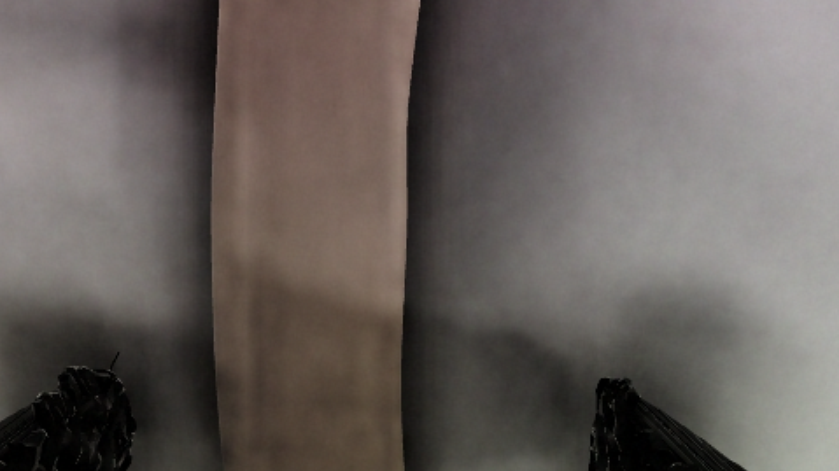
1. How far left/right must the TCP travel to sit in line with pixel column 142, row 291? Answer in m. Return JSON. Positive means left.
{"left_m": 0.029}
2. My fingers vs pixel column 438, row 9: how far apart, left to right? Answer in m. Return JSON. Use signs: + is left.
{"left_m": -0.009}
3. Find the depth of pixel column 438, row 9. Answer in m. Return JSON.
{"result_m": 0.081}
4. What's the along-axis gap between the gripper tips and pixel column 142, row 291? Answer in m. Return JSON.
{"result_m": 0.006}
